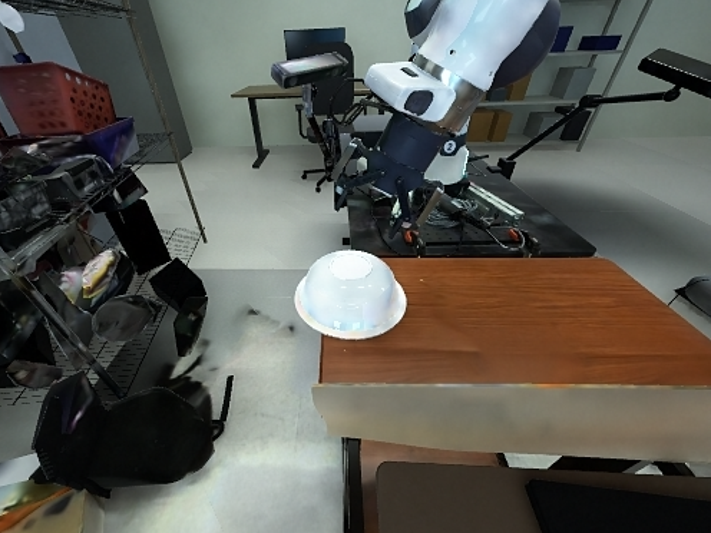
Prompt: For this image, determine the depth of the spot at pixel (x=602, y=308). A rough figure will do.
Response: 0.56 metres

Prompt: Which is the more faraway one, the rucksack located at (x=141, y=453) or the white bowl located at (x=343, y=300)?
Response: the rucksack

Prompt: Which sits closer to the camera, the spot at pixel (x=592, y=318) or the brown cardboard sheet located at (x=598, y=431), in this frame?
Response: the brown cardboard sheet located at (x=598, y=431)

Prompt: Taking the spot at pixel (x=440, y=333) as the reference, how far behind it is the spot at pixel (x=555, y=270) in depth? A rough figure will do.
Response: 0.15 metres

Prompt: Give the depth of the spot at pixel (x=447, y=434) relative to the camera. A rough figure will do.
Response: 0.39 metres

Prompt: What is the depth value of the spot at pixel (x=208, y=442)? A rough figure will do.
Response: 0.95 metres

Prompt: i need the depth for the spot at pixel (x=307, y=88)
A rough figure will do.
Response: 0.60 metres

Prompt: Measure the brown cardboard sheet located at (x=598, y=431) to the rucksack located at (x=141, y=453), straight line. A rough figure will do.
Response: 1.09 metres

